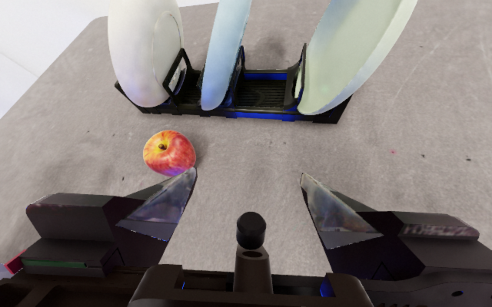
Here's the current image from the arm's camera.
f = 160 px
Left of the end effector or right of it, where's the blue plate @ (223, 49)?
My answer: left.
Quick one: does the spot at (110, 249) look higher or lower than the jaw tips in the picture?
The spot at (110, 249) is lower in the picture.
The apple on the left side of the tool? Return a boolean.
True
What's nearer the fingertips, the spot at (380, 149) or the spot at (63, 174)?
I'd say the spot at (380, 149).
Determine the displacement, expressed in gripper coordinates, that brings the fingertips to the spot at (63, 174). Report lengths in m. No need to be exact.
Move 0.37 m to the left, 0.10 m down and 0.16 m forward.
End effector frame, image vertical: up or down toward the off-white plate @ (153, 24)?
In the picture, up.
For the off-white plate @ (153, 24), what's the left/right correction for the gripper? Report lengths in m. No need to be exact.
From here, 0.13 m to the left.
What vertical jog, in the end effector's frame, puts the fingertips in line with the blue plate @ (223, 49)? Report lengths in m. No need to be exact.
Go 0.11 m up.
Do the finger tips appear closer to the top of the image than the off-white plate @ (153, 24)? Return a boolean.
False.
